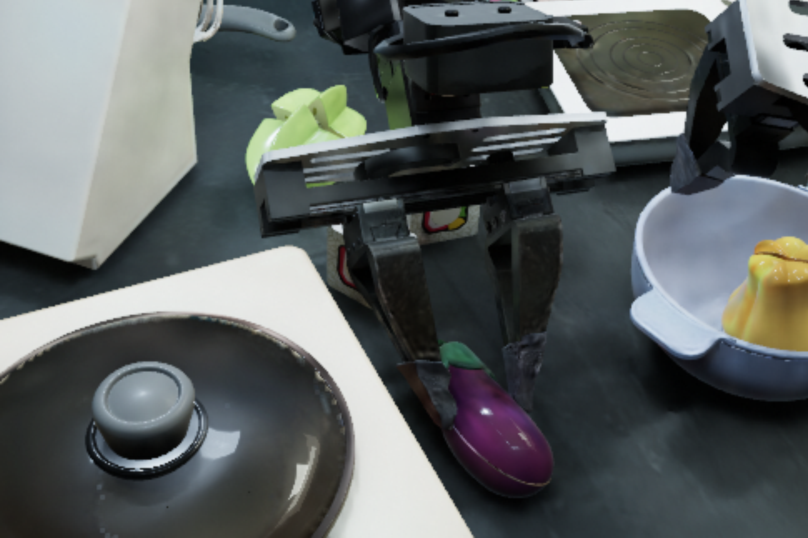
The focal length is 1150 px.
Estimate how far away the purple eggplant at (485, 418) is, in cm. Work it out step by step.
Actual size ≈ 3.2 cm
Opposite edges: (450, 449), (511, 396)
Apparent size = sqrt((511 - 450)^2 + (449 - 396)^2) = 81 px
Distance from the camera = focal length * actual size / apparent size = 1150 * 3.2 / 81 = 45.4 cm
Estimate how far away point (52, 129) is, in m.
0.522
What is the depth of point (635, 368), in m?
0.535
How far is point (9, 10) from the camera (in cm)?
52.5
